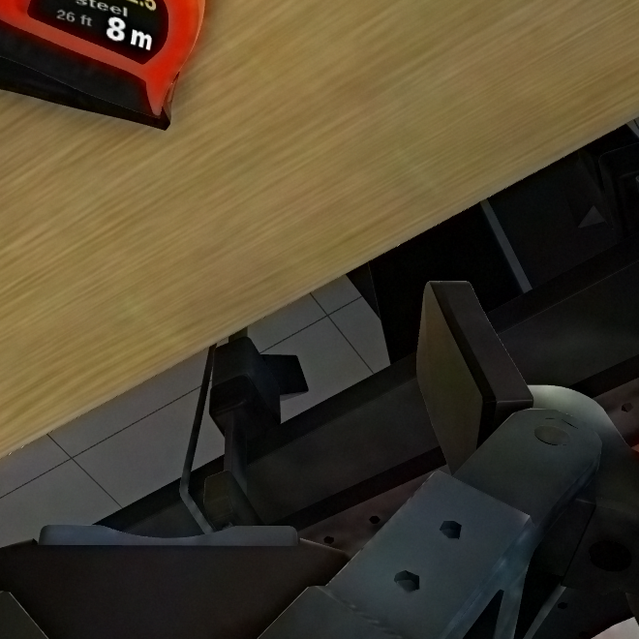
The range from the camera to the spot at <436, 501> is 10.9 centimetres.
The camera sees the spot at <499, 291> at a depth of 53.3 centimetres.
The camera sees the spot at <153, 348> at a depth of 44.9 centimetres.
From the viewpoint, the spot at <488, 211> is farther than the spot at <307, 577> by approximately 53.8 centimetres.
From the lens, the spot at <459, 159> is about 40.3 centimetres away.
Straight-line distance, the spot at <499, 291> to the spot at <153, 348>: 20.1 centimetres.
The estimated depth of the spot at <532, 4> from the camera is 36.6 centimetres.
